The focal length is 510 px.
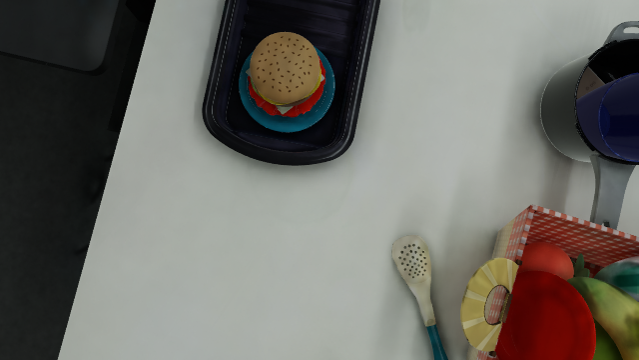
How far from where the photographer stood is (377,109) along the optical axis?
543 millimetres

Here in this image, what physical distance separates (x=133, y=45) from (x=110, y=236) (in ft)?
2.781

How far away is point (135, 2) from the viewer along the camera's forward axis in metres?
1.116

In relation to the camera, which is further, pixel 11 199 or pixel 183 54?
pixel 11 199

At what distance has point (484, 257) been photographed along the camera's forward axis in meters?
0.536

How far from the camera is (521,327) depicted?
0.488m

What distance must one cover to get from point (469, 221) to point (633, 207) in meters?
0.177

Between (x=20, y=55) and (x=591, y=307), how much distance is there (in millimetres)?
628

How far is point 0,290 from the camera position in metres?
1.272

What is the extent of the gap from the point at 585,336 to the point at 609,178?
146 millimetres

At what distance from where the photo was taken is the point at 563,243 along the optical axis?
1.645 ft

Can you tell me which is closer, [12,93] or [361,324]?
[361,324]

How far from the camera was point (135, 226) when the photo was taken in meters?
0.526

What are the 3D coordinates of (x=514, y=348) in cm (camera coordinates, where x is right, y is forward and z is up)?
(18.6, 48.8, -16.0)

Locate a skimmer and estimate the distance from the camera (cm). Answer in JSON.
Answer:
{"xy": [419, 284], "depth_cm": 52.2}

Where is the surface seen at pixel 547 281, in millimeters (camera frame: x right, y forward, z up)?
(207, 466, -92)

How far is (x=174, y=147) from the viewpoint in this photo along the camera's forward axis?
0.533 meters

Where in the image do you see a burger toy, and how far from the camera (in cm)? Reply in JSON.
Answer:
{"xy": [289, 67], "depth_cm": 47.0}

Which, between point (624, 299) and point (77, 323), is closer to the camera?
point (624, 299)
